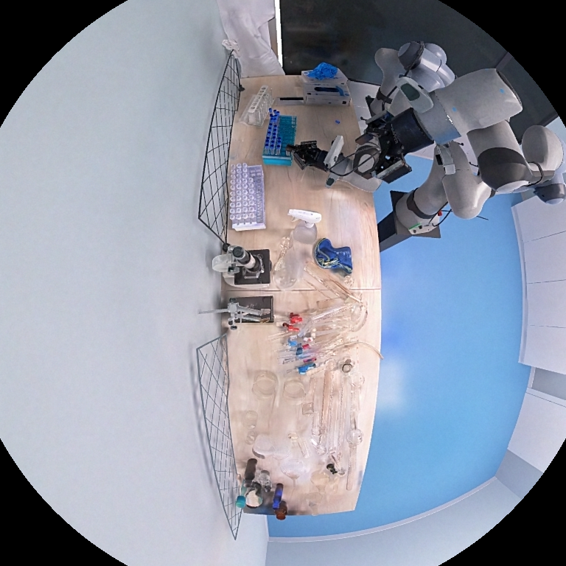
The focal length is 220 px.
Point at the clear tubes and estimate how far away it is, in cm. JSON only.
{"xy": [347, 321], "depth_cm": 77.4}
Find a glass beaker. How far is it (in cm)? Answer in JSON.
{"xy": [260, 385], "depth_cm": 76.7}
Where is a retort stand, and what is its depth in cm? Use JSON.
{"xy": [238, 312], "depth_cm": 78.0}
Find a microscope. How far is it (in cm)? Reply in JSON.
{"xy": [250, 264], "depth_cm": 58.4}
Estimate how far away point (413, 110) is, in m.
0.242
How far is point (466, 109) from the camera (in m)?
0.165
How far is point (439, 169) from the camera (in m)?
0.480
